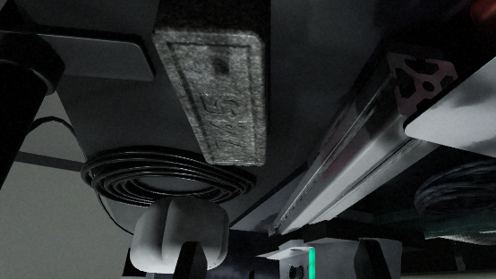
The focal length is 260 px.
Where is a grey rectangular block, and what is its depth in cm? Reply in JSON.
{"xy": [230, 75], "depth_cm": 12.9}
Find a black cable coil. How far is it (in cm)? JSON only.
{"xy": [223, 194], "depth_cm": 32.1}
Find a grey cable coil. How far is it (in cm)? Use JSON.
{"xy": [431, 195], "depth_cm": 26.9}
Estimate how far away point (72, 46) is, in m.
0.139
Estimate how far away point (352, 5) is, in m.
0.123
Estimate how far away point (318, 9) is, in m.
0.125
